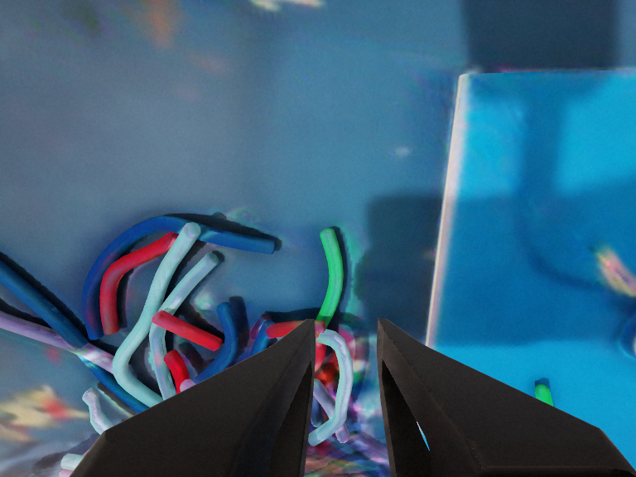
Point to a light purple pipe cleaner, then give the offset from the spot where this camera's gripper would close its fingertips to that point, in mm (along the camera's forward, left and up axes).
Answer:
(22, 325), offset (46, 142, -6)

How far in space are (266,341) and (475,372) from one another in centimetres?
10.6

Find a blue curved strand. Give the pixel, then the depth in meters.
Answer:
[135,230], 0.144 meters

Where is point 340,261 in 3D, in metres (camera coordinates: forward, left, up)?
(0.142, -0.010, -0.010)

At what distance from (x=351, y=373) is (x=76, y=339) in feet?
0.414

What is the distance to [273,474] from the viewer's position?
85 millimetres

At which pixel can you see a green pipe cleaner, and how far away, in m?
(334, 259), 0.141 m

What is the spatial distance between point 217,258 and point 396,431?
0.096m

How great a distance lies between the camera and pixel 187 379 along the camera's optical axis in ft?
0.521

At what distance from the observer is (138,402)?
0.570 feet

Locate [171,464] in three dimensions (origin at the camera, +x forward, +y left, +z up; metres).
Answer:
(0.040, 0.016, -0.026)

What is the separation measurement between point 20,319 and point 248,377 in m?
0.159

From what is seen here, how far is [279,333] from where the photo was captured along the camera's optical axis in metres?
0.147

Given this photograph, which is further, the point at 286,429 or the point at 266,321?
the point at 266,321

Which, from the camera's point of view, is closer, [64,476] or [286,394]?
[286,394]

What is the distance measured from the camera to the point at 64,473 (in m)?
0.186

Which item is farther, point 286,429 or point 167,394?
point 167,394

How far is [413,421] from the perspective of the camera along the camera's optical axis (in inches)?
3.60

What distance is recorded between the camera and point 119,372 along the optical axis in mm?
163

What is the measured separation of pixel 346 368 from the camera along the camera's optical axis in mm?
143
